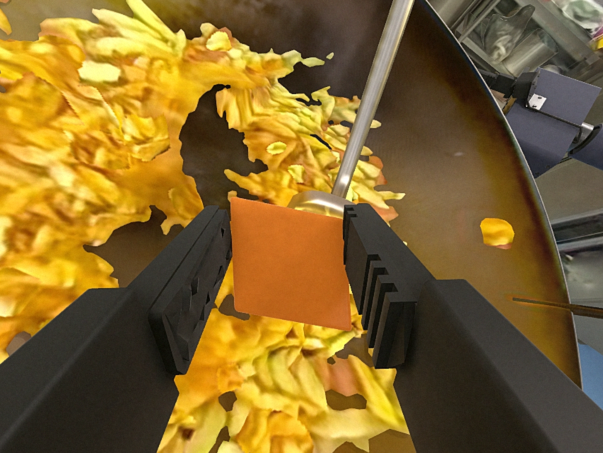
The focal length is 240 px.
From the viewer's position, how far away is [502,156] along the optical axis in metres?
0.245

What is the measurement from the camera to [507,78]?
1.202 feet

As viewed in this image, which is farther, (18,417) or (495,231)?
(495,231)

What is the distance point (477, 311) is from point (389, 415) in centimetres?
20.3

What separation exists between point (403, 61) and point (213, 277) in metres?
0.350

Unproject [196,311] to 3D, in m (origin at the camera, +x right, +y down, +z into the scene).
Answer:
(-0.020, 0.016, 0.045)

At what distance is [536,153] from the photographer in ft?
1.018

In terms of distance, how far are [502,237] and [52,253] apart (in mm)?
389

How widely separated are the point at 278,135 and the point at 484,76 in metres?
0.357

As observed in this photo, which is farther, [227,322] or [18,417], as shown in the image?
[227,322]

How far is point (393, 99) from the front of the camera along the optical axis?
30.2 centimetres

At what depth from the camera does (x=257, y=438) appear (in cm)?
17.2

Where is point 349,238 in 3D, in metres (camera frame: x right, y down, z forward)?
(0.012, 0.003, 0.060)

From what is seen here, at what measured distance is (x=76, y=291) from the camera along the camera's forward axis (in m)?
0.198

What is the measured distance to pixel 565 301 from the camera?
0.601 ft

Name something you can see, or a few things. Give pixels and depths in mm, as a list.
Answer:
- long handled wok spatula (375, 78): 250 mm
- carrot slice (306, 265): 68 mm

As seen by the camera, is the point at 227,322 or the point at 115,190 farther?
the point at 115,190

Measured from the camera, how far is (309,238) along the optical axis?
6.9cm
